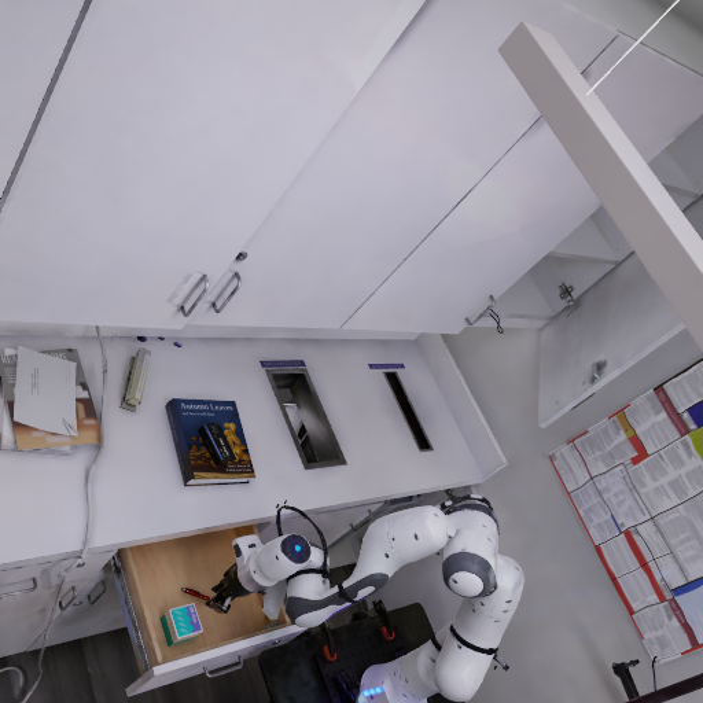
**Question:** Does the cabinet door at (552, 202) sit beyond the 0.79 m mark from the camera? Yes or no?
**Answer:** Yes.

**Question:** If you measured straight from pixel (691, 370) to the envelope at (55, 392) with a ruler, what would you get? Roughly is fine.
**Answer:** 1.7 m.

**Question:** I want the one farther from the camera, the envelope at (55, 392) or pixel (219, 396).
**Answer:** Pixel (219, 396).

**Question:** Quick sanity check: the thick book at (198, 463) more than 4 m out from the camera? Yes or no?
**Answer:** No.

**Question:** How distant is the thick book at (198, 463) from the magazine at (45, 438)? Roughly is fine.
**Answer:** 0.4 m.

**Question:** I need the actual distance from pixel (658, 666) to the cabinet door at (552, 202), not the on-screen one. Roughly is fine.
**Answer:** 1.4 m.

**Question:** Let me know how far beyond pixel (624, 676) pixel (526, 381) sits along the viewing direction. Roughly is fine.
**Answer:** 0.5 m.

